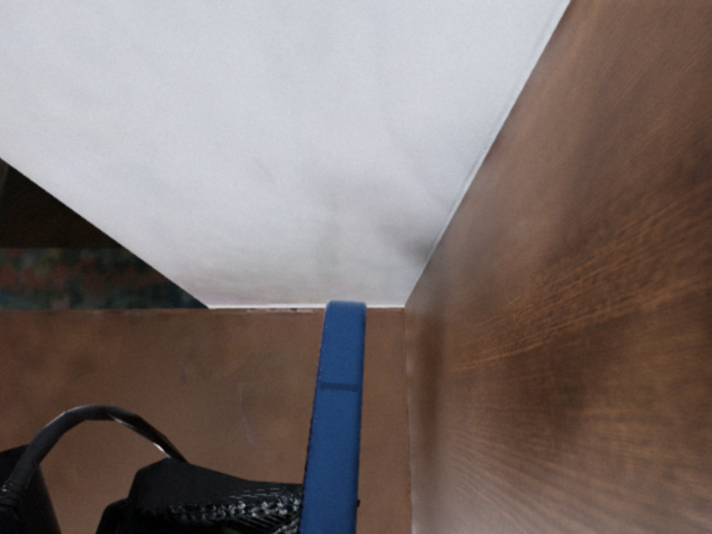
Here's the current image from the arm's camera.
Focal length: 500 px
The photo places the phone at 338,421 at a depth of 77 mm.
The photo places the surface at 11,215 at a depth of 625 mm.
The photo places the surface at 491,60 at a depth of 267 mm.
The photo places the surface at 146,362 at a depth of 872 mm.
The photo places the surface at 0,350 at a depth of 881 mm.
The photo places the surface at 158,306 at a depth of 1176 mm.
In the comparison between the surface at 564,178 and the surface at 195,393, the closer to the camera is the surface at 564,178.
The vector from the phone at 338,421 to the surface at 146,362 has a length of 884 mm.
